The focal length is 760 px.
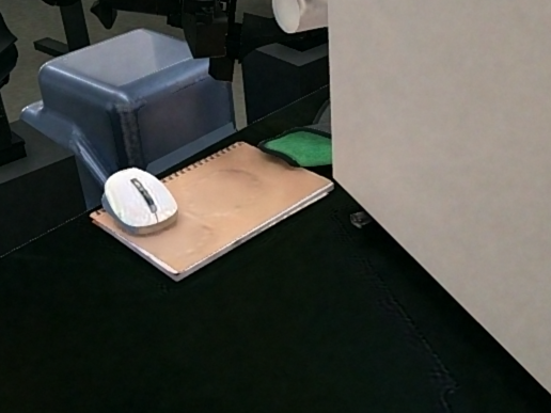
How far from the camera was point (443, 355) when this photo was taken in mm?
590

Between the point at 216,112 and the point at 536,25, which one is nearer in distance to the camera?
the point at 536,25

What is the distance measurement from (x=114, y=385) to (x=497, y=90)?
1.172ft

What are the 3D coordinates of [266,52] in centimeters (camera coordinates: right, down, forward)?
(-1.3, -23.4, 115.4)

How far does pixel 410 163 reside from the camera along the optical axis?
59.7cm

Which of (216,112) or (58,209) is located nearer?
(58,209)

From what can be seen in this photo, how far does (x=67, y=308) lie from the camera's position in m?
0.67

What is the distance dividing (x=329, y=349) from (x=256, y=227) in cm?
17.7

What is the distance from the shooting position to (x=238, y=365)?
599 millimetres

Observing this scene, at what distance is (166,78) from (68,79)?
134 millimetres

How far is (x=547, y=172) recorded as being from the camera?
0.44 metres

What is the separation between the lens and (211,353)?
61.2 cm

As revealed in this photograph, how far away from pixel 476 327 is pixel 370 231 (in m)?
0.16

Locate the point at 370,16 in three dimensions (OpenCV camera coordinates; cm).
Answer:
(7.5, -15.0, 59.4)

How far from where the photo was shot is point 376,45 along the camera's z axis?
1.958 feet

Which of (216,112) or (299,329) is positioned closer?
(299,329)

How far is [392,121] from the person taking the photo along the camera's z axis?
606 mm
